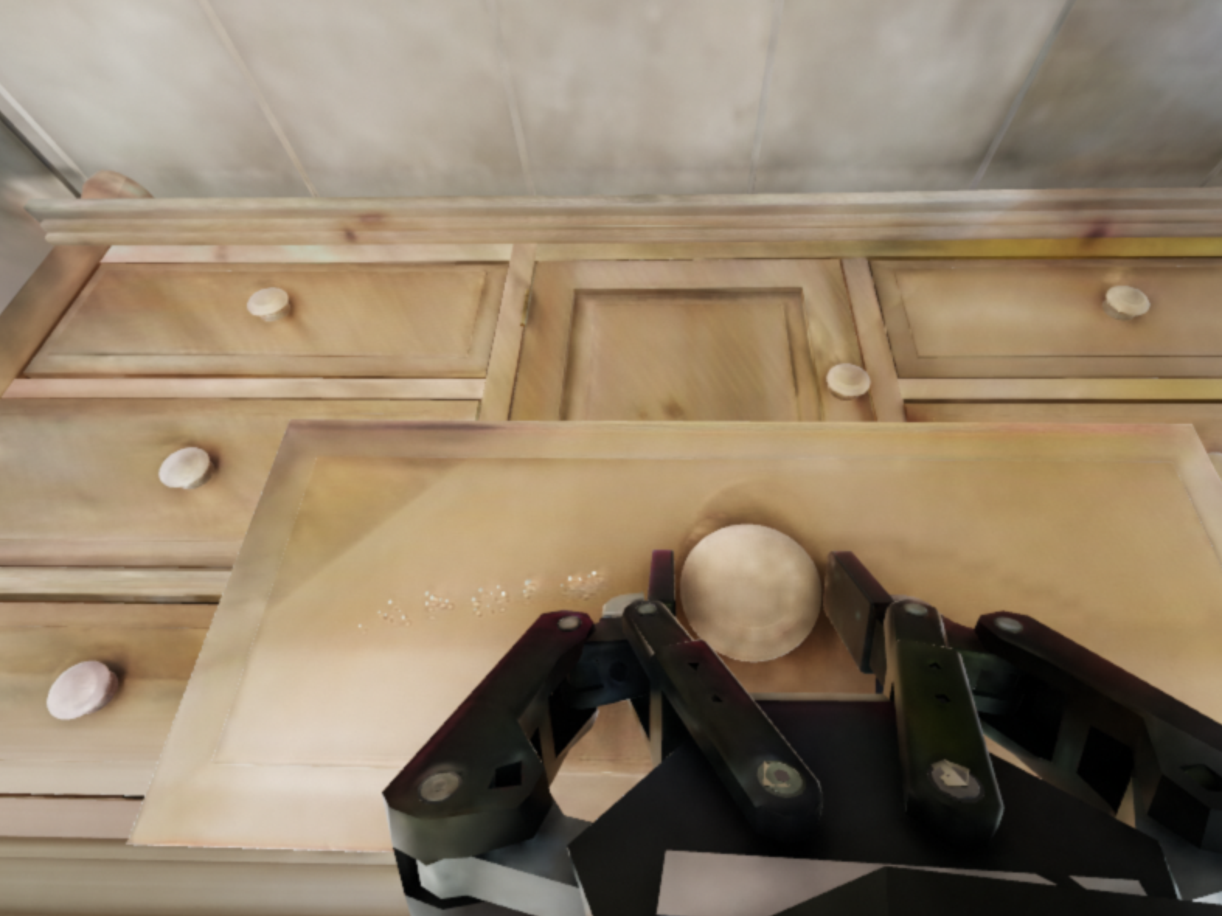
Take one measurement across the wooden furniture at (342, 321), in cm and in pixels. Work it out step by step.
Actual size ≈ 52.2 cm
Edges: (60, 321), (496, 321)
Apparent size = 496 - 60 = 436 px
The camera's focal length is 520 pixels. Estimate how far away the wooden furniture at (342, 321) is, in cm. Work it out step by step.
Depth = focal length · actual size / apparent size = 520 · 52.2 / 436 = 62.3 cm
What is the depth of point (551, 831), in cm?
7.9
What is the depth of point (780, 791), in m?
0.070
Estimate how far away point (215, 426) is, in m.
0.542
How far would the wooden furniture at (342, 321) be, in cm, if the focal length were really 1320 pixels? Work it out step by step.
Depth = focal length · actual size / apparent size = 1320 · 52.2 / 436 = 158.0 cm
